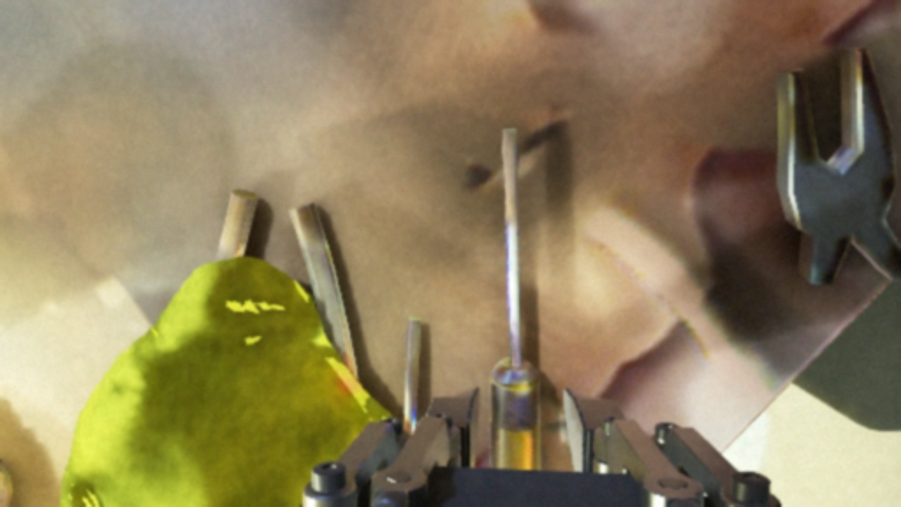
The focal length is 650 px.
I can touch point column 407, row 379 with my fingertips by moving 43 mm left, 3 mm up and 9 mm forward.
Measured sideways from the fingers, the position of the thin rod @ column 414, row 337 is 40 mm left.
Measured sideways from the fingers, the position of point column 407, row 416 is 44 mm left.
The horizontal offset in the image from the tool tip to point column 335, row 333 is 70 mm left.
